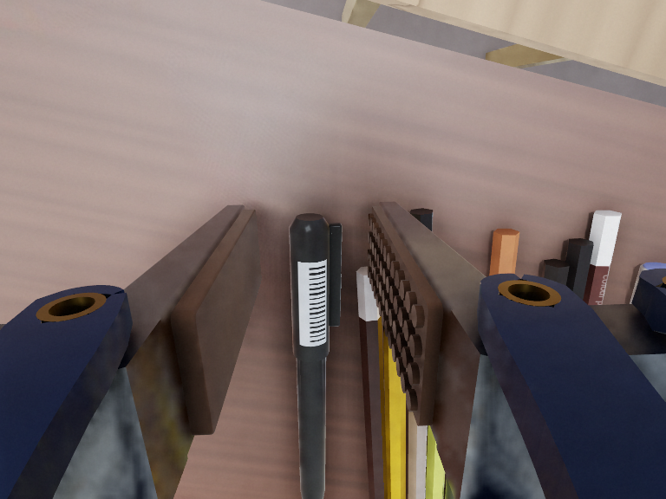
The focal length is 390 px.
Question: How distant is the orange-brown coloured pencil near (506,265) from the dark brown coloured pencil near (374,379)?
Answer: 5.7 cm

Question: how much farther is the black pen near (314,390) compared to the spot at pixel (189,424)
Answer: 7.3 cm

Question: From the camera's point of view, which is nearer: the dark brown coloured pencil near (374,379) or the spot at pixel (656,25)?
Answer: the dark brown coloured pencil near (374,379)

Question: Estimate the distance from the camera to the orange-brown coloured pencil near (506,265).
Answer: 11.8 cm

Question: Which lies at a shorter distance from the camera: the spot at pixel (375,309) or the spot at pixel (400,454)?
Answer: the spot at pixel (375,309)

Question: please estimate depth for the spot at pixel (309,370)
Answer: 12.4 cm

